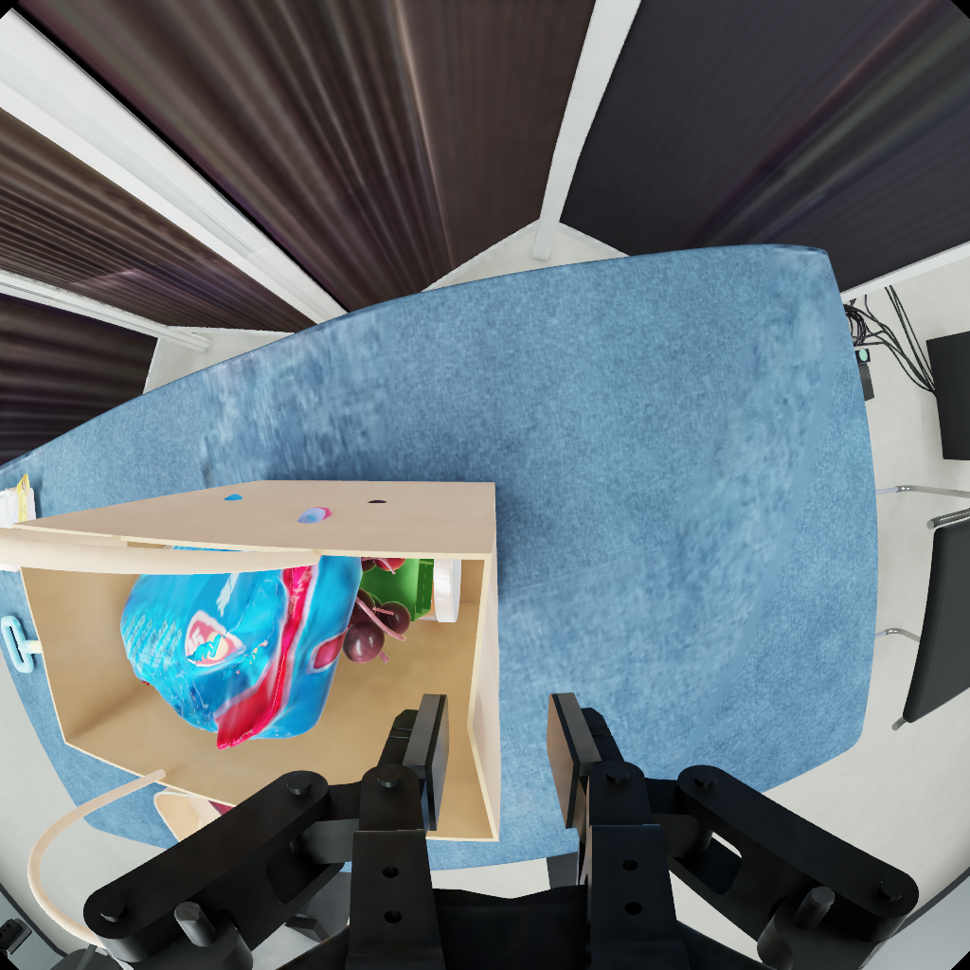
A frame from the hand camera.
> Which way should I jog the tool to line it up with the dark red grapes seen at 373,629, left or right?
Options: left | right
left
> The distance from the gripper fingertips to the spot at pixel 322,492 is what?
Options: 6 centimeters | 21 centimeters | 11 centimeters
21 centimeters
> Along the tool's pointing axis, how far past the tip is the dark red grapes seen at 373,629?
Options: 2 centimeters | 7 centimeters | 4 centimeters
7 centimeters
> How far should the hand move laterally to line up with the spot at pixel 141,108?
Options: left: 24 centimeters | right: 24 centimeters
left: 24 centimeters
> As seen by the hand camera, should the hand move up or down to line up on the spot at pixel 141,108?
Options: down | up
up
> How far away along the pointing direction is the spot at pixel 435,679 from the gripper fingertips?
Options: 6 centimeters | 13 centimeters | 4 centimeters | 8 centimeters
13 centimeters
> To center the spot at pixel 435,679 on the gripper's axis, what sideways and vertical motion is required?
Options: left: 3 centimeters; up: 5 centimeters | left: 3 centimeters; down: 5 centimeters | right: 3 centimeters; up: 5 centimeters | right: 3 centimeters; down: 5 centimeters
left: 3 centimeters; down: 5 centimeters
